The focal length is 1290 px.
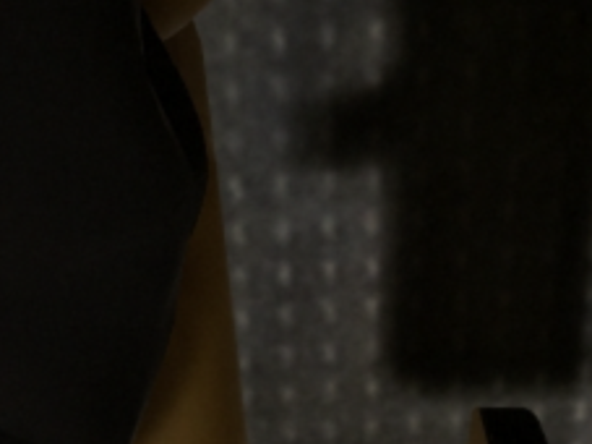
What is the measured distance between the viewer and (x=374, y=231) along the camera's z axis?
0.74 m

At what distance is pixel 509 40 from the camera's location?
0.70m

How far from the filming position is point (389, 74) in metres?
0.70

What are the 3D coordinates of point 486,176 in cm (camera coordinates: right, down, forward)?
(10.6, -2.5, 73.7)

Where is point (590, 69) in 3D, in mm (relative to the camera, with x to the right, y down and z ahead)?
(158, -82, 715)

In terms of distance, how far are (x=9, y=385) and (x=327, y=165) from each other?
0.51 meters

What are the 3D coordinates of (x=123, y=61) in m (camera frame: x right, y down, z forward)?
(-0.027, -0.025, 0.203)

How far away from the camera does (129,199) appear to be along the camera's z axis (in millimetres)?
212

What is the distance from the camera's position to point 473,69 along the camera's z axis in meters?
0.71

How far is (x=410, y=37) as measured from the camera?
0.70 metres

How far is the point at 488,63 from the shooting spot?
0.71 metres

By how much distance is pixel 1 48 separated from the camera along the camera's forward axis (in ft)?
0.62

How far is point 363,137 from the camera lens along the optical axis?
0.72 m
